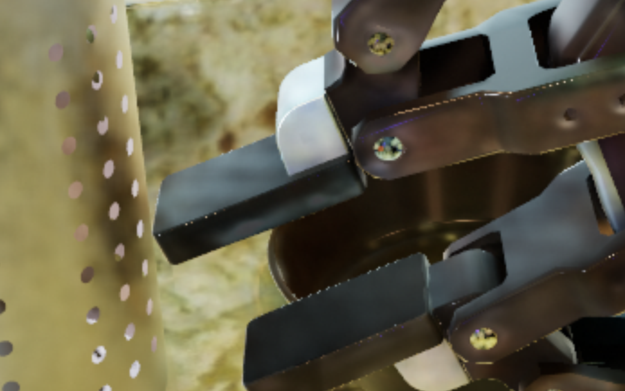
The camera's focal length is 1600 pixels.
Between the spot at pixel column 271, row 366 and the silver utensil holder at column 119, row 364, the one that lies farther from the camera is the silver utensil holder at column 119, row 364.
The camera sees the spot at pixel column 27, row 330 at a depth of 49 cm.
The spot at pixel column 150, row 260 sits 54 cm from the camera.
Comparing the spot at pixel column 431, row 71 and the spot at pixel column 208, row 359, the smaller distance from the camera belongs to the spot at pixel column 431, row 71.
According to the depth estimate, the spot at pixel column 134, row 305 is 52 cm from the camera.
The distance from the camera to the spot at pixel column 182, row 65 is 64 cm.
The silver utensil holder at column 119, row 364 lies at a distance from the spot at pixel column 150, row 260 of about 4 cm.
